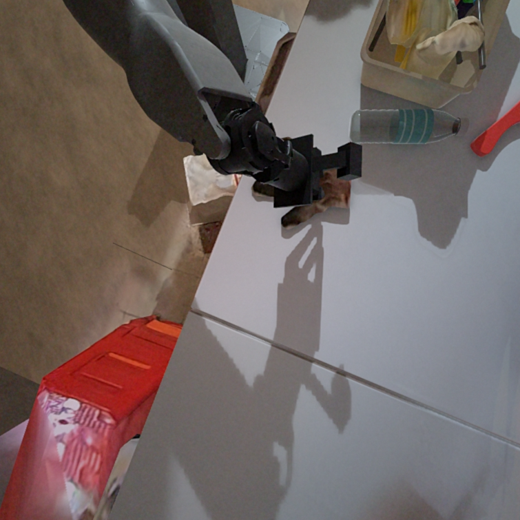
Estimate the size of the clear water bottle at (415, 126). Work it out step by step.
Physical size ≈ 19.1 cm
Edges: (349, 126), (460, 126)
Apparent size = 460 - 349 = 111 px
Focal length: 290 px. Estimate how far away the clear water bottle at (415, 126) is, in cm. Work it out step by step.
Depth = focal length * physical size / apparent size = 290 * 19.1 / 111 = 49.9 cm
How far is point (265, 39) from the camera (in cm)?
117.5
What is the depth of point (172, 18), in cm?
32.7
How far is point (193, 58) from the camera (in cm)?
29.4
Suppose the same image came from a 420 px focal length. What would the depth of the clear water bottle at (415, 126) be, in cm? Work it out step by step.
Depth = focal length * physical size / apparent size = 420 * 19.1 / 111 = 72.3 cm
